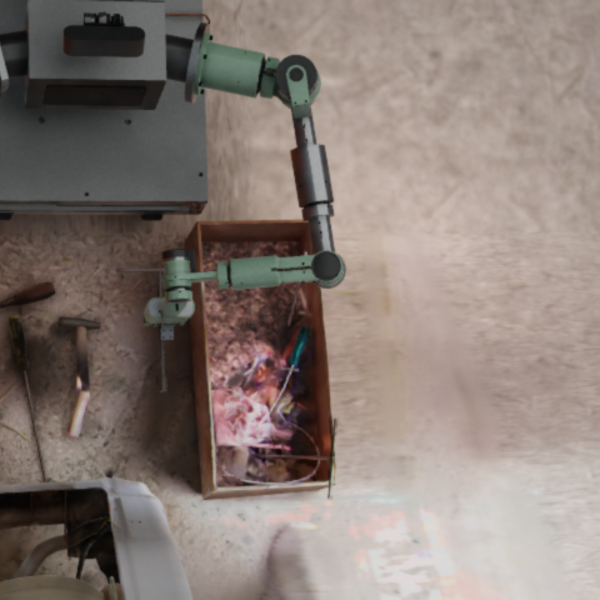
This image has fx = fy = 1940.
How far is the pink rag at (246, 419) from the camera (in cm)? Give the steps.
True size ≈ 11.2 cm
Endpoints: (245, 447), (248, 397)
Apparent size = √((248 − 245)² + (447 − 397)²) = 50 px
Distance = focal length × true size ÷ apparent size = 1940 × 11.2 ÷ 50 = 434.6 cm
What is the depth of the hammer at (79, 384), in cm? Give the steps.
True size ≈ 26.8 cm
Endpoints: (79, 317), (79, 433)
Apparent size = 433 − 317 = 116 px
Distance = focal length × true size ÷ apparent size = 1940 × 26.8 ÷ 116 = 448.2 cm
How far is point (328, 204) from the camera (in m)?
3.999
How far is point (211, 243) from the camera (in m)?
4.533
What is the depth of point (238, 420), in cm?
438.0
